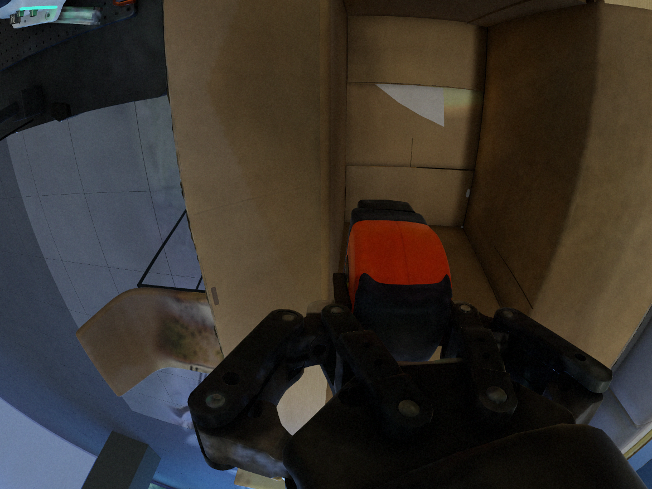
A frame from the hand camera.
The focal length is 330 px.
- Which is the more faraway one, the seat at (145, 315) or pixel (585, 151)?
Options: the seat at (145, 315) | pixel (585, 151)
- the seat at (145, 315)
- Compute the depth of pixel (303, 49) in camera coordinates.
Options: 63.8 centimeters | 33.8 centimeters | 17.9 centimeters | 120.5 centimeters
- 17.9 centimeters
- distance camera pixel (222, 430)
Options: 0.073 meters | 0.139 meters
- 0.073 meters
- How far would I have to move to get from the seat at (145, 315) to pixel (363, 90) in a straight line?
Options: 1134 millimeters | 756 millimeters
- 1134 millimeters
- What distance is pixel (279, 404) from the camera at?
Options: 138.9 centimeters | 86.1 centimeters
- 86.1 centimeters
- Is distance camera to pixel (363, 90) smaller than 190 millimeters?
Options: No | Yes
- No
